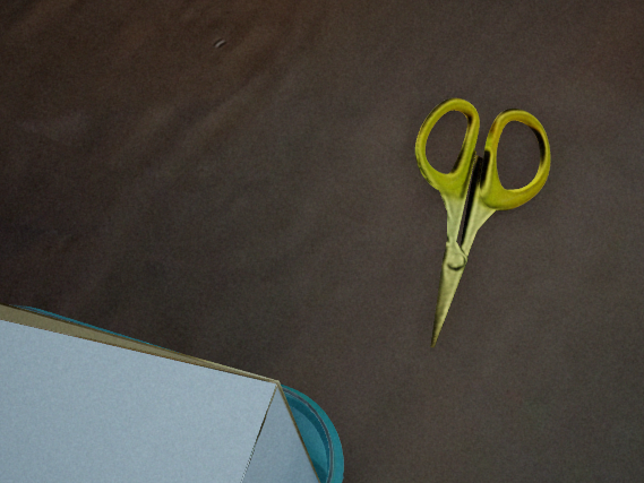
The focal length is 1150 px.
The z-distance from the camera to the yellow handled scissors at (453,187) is 43.5 centimeters.
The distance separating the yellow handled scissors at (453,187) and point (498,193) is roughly 1.7 centimeters.
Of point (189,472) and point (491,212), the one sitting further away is point (491,212).
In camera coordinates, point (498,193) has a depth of 43.0 centimeters.
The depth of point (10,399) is 30.8 centimeters.
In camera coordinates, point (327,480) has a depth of 32.6 centimeters.
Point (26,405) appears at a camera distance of 30.7 centimeters.
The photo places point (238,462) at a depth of 29.4 centimeters.
